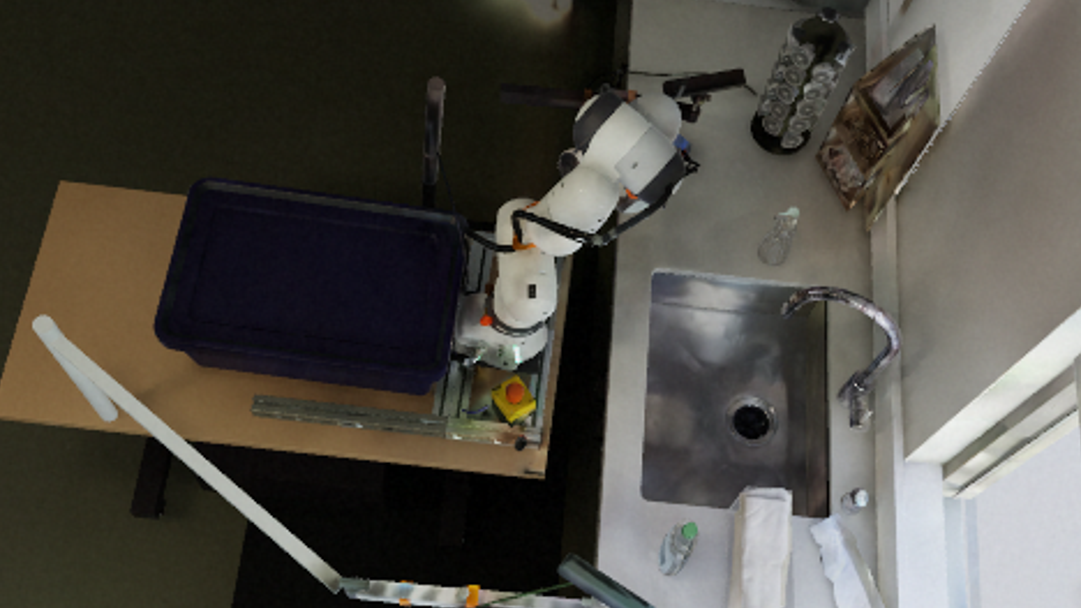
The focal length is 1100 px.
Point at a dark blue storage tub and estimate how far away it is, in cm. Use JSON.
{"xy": [407, 271], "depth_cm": 235.5}
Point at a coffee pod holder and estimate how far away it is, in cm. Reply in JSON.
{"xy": [800, 65], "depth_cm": 239.7}
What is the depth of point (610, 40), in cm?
383.8
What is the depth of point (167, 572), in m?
3.08
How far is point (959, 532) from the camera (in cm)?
238.6
